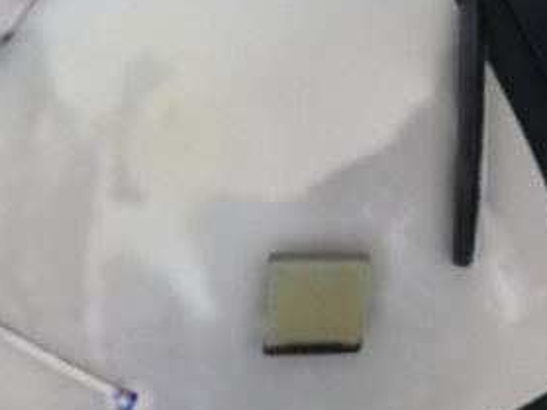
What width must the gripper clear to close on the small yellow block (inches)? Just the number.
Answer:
1.3
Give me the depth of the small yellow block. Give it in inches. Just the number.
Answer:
6.9
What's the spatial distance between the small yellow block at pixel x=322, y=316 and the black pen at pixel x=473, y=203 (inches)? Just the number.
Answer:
2.4
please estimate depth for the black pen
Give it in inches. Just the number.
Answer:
6.3
